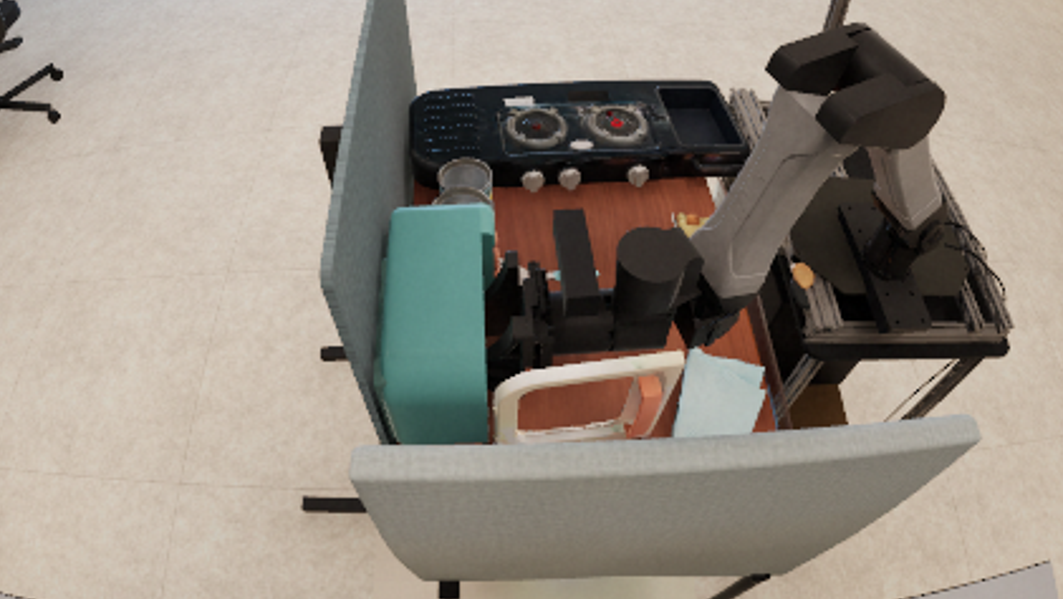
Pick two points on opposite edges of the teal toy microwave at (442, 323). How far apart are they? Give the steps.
Real span ≈ 9.0 cm
Endpoints: (379, 319), (484, 326)
Span in pixels = √((484 - 379)² + (326 - 319)²) = 105 px
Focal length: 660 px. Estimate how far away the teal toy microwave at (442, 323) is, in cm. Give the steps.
Distance from the camera = focal length · real span / span in pixels = 660 · 9.0 / 105 = 56.6 cm
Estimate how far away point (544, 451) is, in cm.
44.3
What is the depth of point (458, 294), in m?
0.570
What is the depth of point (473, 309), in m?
0.560
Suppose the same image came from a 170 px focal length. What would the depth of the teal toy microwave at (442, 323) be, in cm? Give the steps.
Distance from the camera = focal length · real span / span in pixels = 170 · 9.0 / 105 = 14.6 cm
